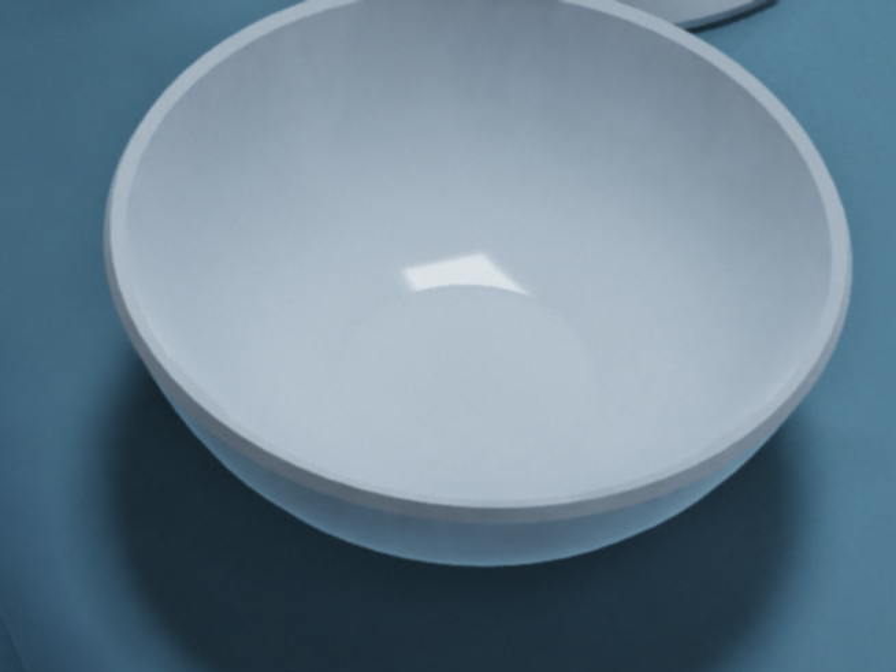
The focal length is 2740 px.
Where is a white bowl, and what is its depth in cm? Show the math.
Pixel: (416, 360)
Edges: (108, 283), (850, 283)
Apparent size = 850 - 108 = 742 px
Actual size ≈ 9.7 cm
Depth = focal length × actual size / apparent size = 2740 × 9.7 / 742 = 35.8 cm
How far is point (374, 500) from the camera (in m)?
0.334
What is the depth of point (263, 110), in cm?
39.2
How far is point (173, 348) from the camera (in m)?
0.365
